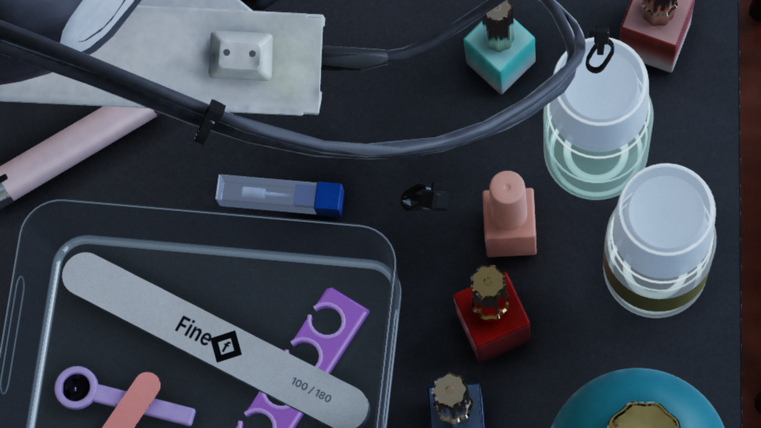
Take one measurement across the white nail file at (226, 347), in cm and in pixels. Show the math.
True span ≈ 17.6 cm
Opposite edges: (65, 265), (367, 420)
Span in the image = √((367 - 65)² + (420 - 265)²) = 339 px
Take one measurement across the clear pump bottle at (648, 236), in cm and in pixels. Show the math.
True span ≈ 5.3 cm
Opposite edges: (607, 225), (713, 255)
Span in the image = √((713 - 607)² + (255 - 225)²) = 110 px
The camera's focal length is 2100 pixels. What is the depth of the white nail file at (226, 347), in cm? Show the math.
Depth = focal length · true span / span in the image = 2100 · 17.6 / 339 = 109.0 cm
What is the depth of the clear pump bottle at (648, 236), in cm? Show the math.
Depth = focal length · true span / span in the image = 2100 · 5.3 / 110 = 101.2 cm
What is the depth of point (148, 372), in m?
1.05
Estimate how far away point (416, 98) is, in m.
1.10
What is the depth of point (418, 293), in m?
1.07
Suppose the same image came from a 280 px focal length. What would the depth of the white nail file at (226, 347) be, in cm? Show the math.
Depth = focal length · true span / span in the image = 280 · 17.6 / 339 = 14.5 cm
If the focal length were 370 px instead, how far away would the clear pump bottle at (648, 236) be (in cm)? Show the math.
Depth = focal length · true span / span in the image = 370 · 5.3 / 110 = 17.8 cm
